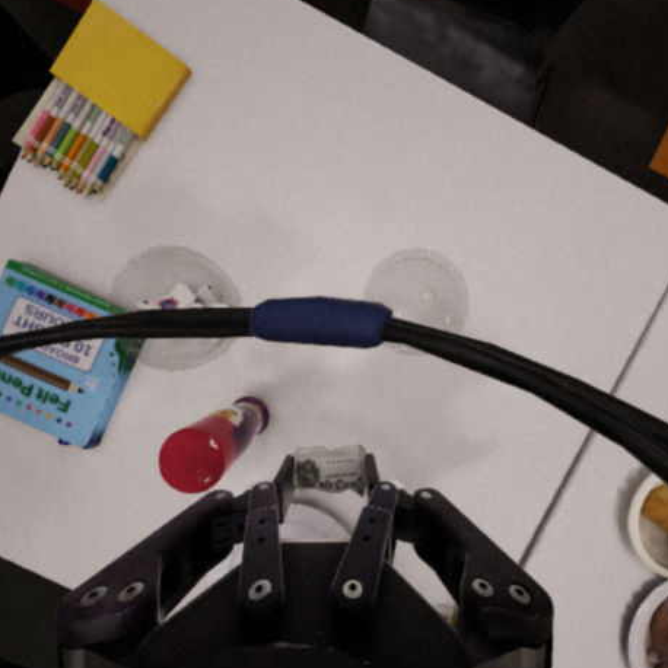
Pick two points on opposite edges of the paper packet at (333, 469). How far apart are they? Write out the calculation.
Real size ≈ 4.5 cm
Opposite edges: (294, 468), (364, 471)
Apparent size = √((364 - 294)² + (471 - 468)²) = 70 px
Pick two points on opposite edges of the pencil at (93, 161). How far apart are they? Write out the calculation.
Real size ≈ 9.5 cm
Opposite edges: (76, 193), (117, 121)
Apparent size = √((117 - 76)² + (193 - 121)²) = 83 px
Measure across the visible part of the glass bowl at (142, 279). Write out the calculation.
Real size ≈ 11.0 cm
Opposite edges: (112, 281), (228, 275)
Apparent size = √((228 - 112)² + (281 - 275)²) = 116 px
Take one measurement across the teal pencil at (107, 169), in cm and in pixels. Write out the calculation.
Real size ≈ 8.3 cm
Opposite edges: (94, 193), (131, 130)
Apparent size = √((131 - 94)² + (193 - 130)²) = 73 px
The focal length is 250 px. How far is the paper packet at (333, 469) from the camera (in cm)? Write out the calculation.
Distance from the camera = focal length · real size / apparent size = 250 · 4.5 / 70 = 16.1 cm
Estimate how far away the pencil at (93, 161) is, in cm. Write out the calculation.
Distance from the camera = focal length · real size / apparent size = 250 · 9.5 / 83 = 28.6 cm
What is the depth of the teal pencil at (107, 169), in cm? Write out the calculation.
Distance from the camera = focal length · real size / apparent size = 250 · 8.3 / 73 = 28.4 cm
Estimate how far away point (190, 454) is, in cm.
18.6
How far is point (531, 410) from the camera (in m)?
0.313
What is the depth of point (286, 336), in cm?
6.0
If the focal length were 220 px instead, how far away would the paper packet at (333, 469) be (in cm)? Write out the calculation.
Distance from the camera = focal length · real size / apparent size = 220 · 4.5 / 70 = 14.1 cm
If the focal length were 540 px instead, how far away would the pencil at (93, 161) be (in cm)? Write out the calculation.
Distance from the camera = focal length · real size / apparent size = 540 · 9.5 / 83 = 61.8 cm
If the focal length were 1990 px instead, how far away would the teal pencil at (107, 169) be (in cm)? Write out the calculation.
Distance from the camera = focal length · real size / apparent size = 1990 · 8.3 / 73 = 226.3 cm
